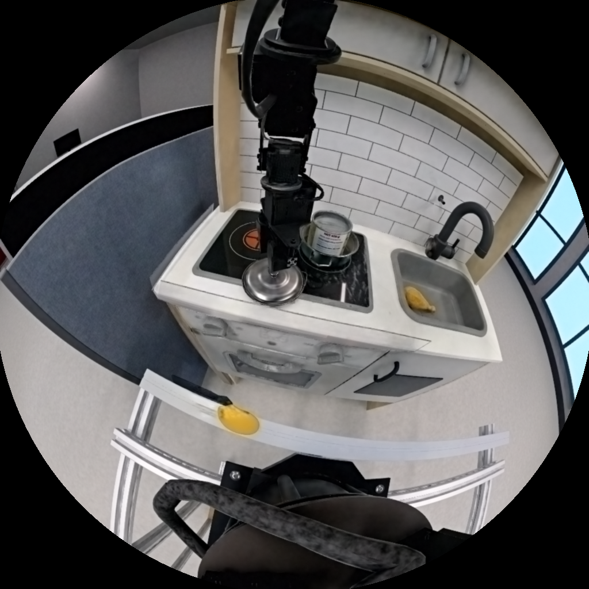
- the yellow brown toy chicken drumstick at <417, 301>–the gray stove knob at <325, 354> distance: 22.7 centimetres
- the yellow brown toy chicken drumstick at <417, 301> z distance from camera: 36.4 centimetres
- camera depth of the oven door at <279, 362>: 39.5 centimetres
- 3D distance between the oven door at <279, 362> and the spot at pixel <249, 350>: 6.7 centimetres
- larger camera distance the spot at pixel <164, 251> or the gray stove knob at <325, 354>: the spot at pixel <164, 251>
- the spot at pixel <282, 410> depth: 77.2 centimetres
